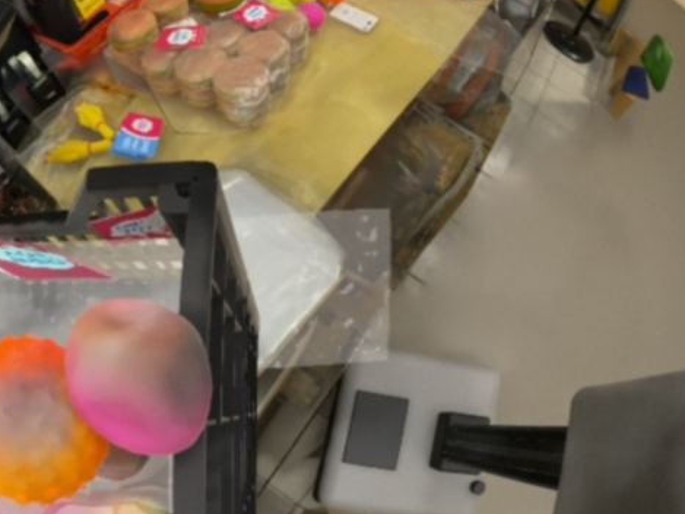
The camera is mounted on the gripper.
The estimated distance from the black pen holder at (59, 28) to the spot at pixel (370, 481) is 1342 mm.
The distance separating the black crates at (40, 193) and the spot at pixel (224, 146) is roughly 301 mm.
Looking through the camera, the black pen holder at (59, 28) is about 659 mm away.
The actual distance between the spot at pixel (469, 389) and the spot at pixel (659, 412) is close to 896 mm.
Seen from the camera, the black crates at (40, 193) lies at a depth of 492 mm.
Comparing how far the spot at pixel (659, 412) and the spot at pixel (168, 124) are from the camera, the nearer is the spot at pixel (659, 412).
